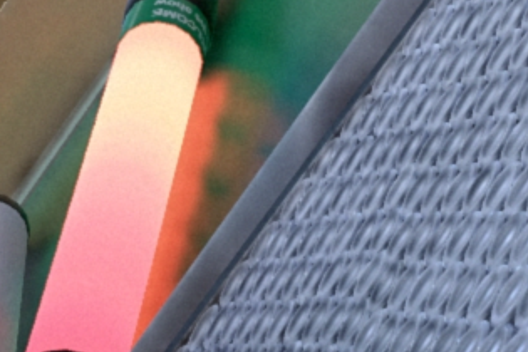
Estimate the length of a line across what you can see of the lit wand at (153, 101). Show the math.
Real size ≈ 2.7 cm
Edge pixels: (105, 88), (189, 112)
Size in pixels = sqrt((189 - 105)^2 + (112 - 88)^2) = 87 px
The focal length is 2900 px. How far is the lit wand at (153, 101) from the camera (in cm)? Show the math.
Distance from the camera = focal length * real size / size in pixels = 2900 * 2.7 / 87 = 90.0 cm
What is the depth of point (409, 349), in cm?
42.0
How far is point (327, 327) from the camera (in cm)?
46.7
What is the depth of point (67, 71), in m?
1.114
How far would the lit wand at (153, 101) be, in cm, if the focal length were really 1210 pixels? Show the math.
Distance from the camera = focal length * real size / size in pixels = 1210 * 2.7 / 87 = 37.6 cm
